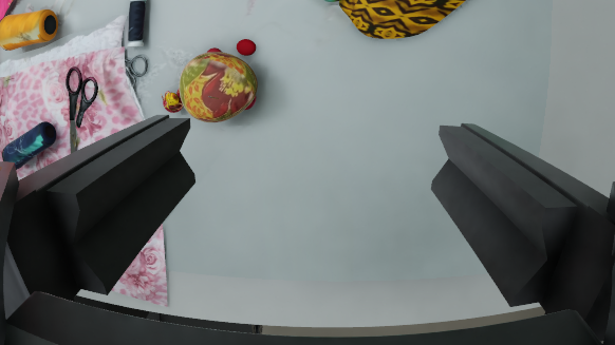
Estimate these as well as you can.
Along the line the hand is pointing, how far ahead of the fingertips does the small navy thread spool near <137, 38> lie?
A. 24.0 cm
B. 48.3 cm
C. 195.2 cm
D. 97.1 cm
A.

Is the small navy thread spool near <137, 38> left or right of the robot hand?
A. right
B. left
B.

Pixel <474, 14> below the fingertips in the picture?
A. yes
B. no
B.

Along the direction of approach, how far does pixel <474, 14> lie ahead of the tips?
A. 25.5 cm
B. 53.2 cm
A.

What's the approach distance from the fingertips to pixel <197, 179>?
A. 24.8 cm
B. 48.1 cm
A.

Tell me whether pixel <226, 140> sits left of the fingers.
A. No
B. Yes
B.

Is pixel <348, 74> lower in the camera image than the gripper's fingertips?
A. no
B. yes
A.

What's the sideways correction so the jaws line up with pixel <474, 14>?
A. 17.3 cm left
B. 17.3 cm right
B.

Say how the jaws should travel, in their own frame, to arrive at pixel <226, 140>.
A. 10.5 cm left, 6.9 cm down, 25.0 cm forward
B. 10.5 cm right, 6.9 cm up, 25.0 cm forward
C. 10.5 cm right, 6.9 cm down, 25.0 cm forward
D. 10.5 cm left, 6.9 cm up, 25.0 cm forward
A.

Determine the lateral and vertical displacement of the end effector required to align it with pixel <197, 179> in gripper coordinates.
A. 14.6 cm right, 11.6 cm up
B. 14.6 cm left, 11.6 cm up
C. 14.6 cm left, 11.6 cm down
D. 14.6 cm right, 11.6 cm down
C.

